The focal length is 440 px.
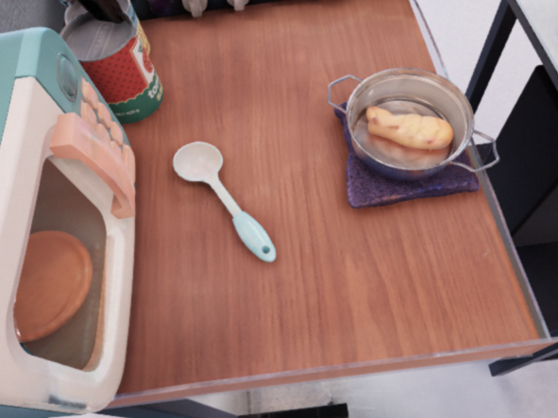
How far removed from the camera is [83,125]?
0.277 metres

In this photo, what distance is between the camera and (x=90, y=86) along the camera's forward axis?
1.067 ft

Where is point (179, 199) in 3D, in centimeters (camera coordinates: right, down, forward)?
(-8.6, -0.8, 38.3)

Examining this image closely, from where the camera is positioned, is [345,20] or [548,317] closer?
[345,20]

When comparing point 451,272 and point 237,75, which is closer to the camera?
point 451,272

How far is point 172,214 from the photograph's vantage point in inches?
14.84

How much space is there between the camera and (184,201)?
15.04 inches

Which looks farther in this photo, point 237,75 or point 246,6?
point 246,6

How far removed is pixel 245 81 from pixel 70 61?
0.585ft

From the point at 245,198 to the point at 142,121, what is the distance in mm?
141

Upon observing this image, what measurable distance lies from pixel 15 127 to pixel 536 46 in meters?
0.467

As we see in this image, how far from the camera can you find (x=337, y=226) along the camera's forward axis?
35.6 cm

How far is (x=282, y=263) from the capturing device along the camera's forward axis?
34.6cm

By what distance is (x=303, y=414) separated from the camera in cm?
90.2

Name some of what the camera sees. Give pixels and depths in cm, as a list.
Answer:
- white spoon (198, 159): 39.7 cm
- light yellow food (441, 134): 35.1 cm

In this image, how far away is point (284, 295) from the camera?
33.4 cm

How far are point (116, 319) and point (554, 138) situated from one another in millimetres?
654

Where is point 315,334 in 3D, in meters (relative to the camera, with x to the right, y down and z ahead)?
(0.026, 0.090, 0.318)
